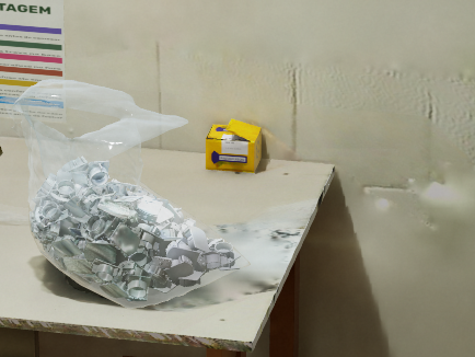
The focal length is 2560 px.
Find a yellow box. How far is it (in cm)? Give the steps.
Position in the image: (223, 147)
Opposite edges: (205, 146), (261, 146)
Size in pixels = 261 - 205 = 56 px
Real size ≈ 8.8 cm
Depth = focal length * real size / size in pixels = 2560 * 8.8 / 56 = 402.3 cm
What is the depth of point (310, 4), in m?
3.777
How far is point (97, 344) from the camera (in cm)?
408.5
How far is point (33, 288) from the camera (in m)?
3.473
